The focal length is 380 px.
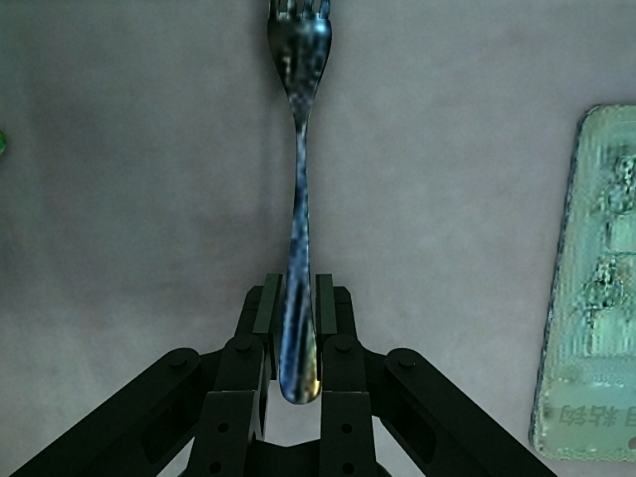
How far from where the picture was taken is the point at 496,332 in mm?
182

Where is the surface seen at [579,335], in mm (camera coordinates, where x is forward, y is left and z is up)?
(179, -124, -46)

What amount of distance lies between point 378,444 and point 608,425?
0.381ft

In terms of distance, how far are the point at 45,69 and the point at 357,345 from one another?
0.538 feet

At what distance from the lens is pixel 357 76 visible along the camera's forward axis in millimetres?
154

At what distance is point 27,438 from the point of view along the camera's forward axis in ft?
0.65

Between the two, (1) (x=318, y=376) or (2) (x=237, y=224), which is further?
(2) (x=237, y=224)

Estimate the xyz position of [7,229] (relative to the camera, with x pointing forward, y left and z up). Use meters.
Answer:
(0.170, 0.140, 0.004)

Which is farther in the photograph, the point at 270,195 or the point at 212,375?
the point at 270,195

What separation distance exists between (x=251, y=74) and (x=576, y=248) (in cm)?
16.0

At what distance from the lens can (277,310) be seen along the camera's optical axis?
5.30 inches

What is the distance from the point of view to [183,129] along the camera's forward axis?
0.16 m

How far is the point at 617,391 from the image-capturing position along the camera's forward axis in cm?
18.6

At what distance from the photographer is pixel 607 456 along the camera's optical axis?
0.20 meters

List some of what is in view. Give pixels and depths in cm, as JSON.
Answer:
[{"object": "fork", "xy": [295, 60], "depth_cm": 13.9}]

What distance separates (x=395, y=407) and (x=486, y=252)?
0.302 feet

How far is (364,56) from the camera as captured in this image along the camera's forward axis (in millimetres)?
152

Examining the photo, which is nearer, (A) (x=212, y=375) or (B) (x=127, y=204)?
(A) (x=212, y=375)
